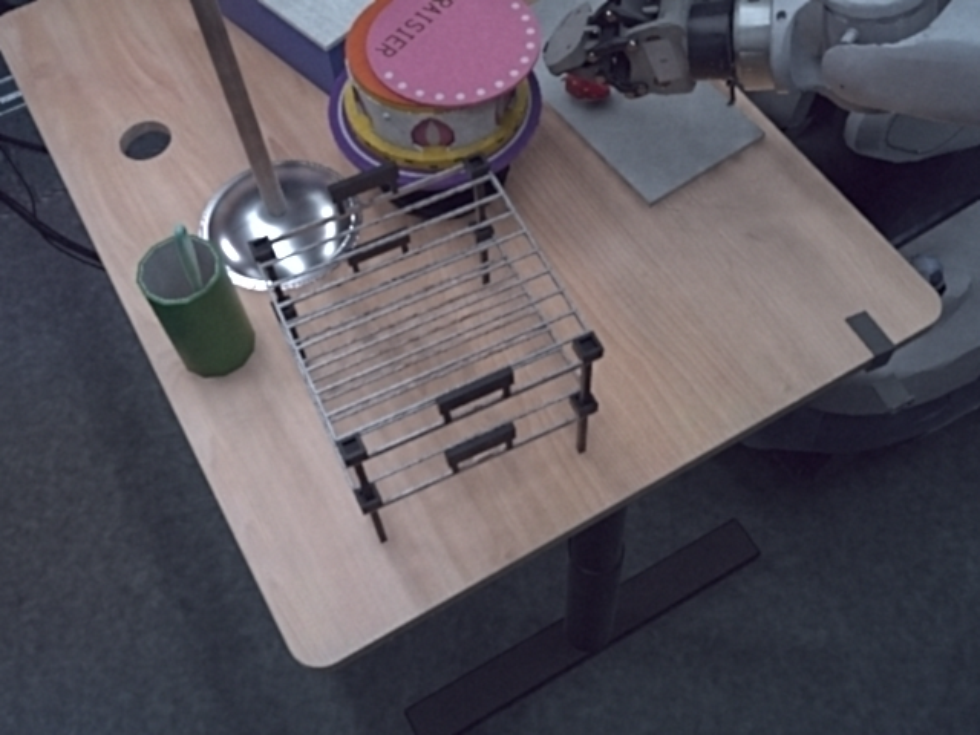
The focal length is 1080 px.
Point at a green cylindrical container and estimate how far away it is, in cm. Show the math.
Pixel: (202, 326)
Edges: (162, 240), (236, 370)
Size in the image = √((236 − 162)² + (370 − 240)²) = 150 px
Real size ≈ 12.5 cm
Distance = focal length × real size / size in the image = 1080 × 12.5 / 150 = 90.0 cm
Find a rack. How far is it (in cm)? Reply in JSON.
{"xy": [475, 447], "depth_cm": 73.5}
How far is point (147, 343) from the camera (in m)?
0.914
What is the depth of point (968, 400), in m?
1.314
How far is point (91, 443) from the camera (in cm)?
155.2
